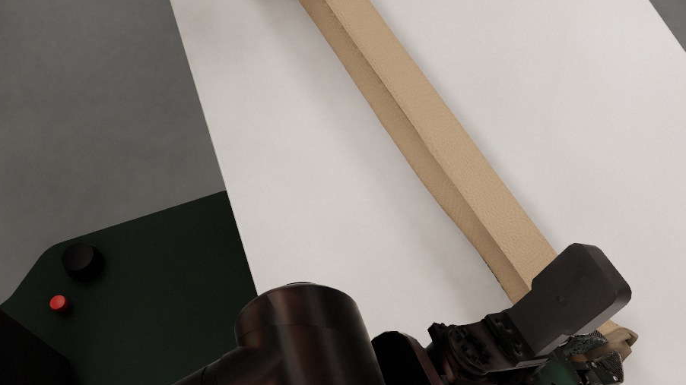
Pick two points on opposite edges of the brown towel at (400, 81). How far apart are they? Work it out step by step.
True size ≈ 7.5 cm
Edge pixels: (369, 104), (419, 68)
Apparent size = √((419 − 369)² + (104 − 68)²) = 62 px
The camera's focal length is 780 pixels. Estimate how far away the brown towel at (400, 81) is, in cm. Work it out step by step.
Distance = focal length × true size ÷ apparent size = 780 × 7.5 ÷ 62 = 94.4 cm
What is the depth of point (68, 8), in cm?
214.7
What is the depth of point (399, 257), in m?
0.873
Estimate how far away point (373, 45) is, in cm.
92.3
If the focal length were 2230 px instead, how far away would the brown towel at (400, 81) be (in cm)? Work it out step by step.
Distance = focal length × true size ÷ apparent size = 2230 × 7.5 ÷ 62 = 269.8 cm
